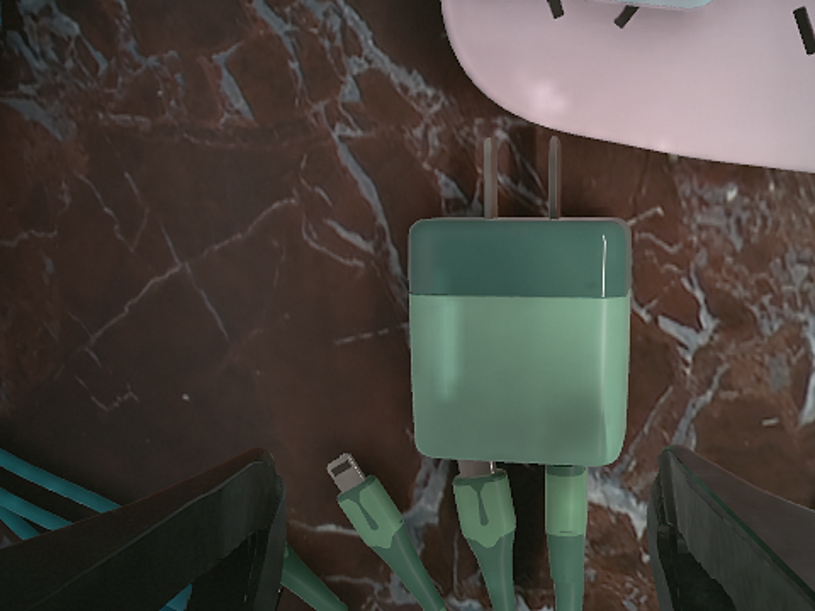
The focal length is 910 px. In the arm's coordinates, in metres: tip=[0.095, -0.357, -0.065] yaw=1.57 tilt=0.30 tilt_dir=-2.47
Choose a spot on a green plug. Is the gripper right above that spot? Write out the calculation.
Green plug: at (508, 291)
Where the gripper would land: (501, 429)
Error right in the image ≈ 0.001 m
Error up in the image ≈ 0.026 m
Image right, in the arm's axes = (cos(yaw), sin(yaw)) = (cos(1.57), sin(1.57)) = (0.001, 1.000)
Image up, in the arm's axes = (-sin(yaw), cos(yaw)) = (-1.000, 0.001)
Move = error right × image right + error up × image up = 0.001 × (0.001, 1.000) + 0.026 × (-1.000, 0.001) = (-0.026, 0.001) m
Goal = tip + move = (0.095, -0.357) + (-0.026, 0.001) = (0.069, -0.356) m
Length of the move = √((-0.026)² + 0.001²) = 0.026 m
Lined up (within 0.02 m)? 0.026 ≥ 0.02, so no
